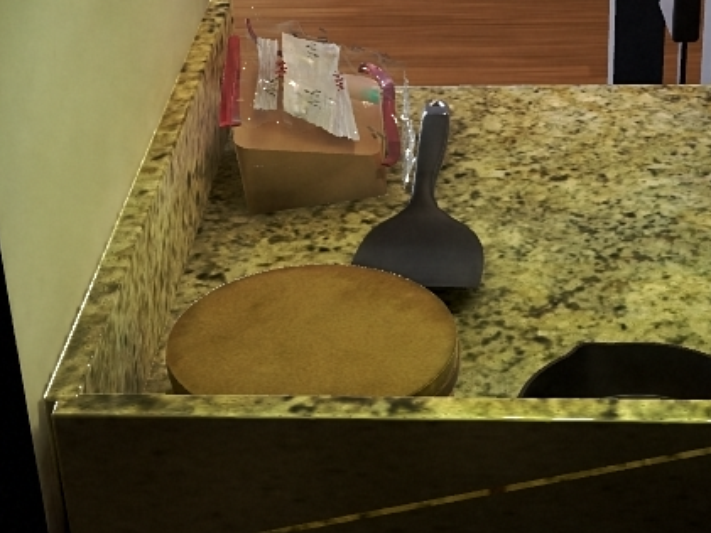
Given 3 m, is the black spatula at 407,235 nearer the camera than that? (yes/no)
yes

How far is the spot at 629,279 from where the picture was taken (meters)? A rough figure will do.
approximately 1.3 m

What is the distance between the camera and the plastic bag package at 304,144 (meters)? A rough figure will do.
approximately 1.4 m

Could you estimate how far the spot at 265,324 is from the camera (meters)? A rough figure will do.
approximately 1.1 m

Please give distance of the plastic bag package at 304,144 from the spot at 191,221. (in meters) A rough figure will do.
approximately 0.1 m

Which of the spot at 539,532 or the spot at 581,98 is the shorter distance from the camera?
the spot at 539,532

